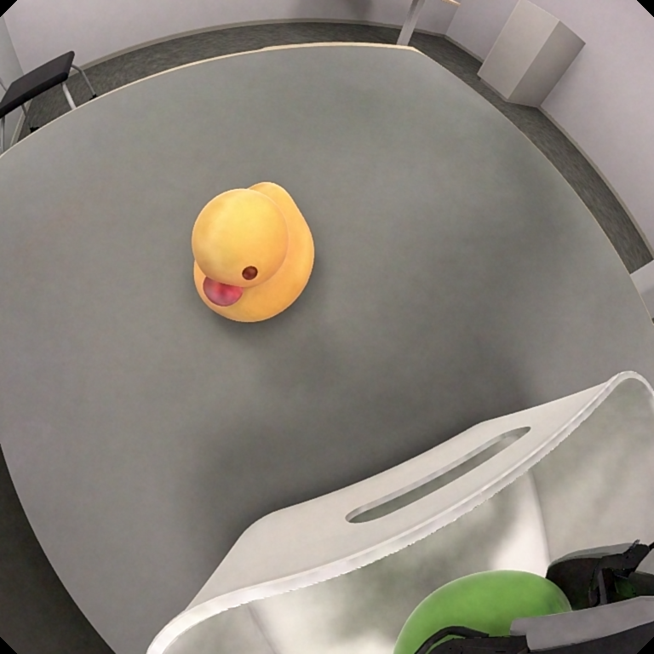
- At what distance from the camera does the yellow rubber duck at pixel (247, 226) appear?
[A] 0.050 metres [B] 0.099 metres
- [B]
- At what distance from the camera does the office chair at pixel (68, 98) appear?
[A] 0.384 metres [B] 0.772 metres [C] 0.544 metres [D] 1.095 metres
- [B]
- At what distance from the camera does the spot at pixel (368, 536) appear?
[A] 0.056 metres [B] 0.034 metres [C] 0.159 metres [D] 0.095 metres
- [A]
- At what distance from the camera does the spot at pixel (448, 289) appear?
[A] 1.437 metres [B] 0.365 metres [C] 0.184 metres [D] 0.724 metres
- [C]
